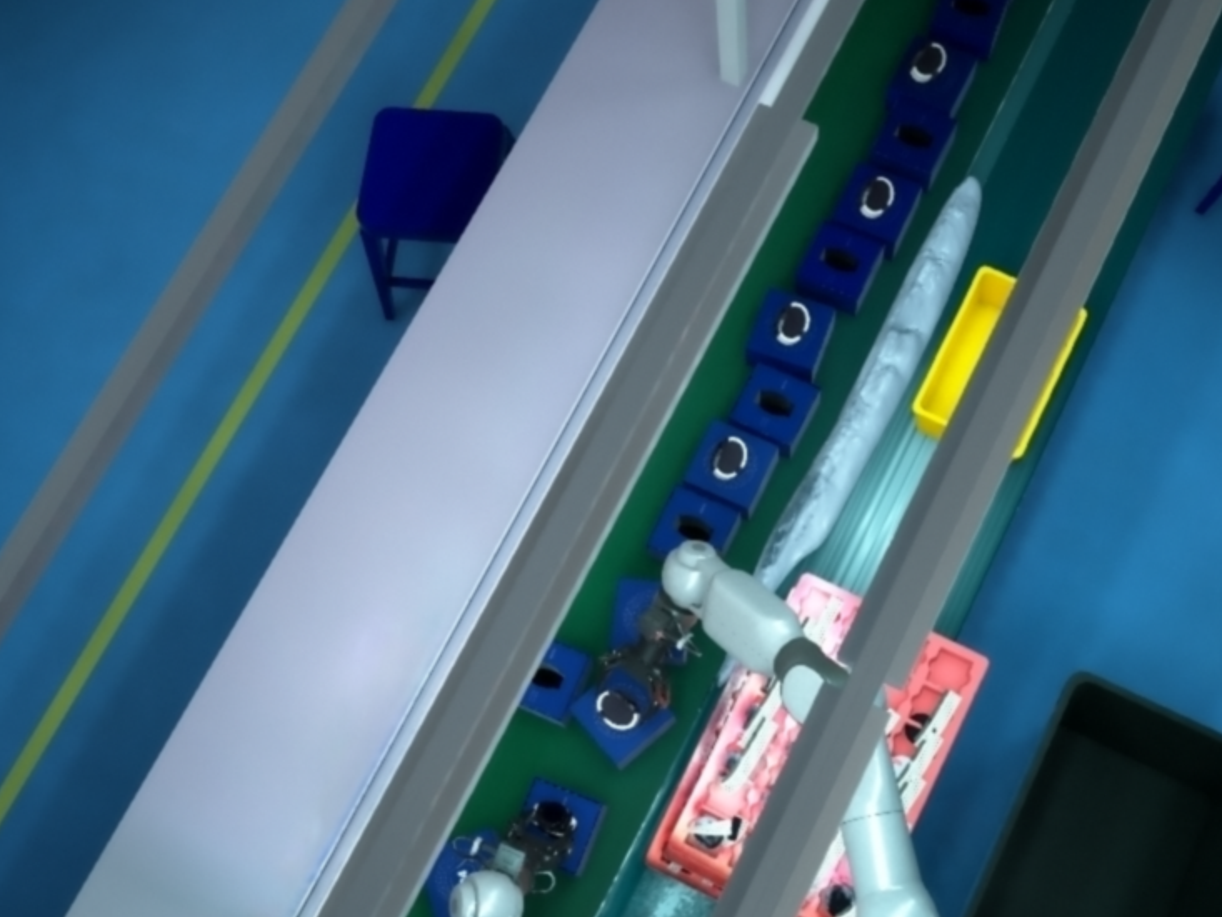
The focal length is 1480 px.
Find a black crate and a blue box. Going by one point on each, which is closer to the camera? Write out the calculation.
Black crate: at (1116, 842), depth ≈ 314.9 cm
Blue box: at (832, 282), depth ≈ 264.5 cm
Depths: 264.5 < 314.9
Closer: blue box
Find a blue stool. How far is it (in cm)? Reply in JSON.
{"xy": [407, 179], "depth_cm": 326.9}
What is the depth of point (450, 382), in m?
2.736
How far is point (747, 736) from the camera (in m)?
2.378
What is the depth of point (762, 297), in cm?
272.7
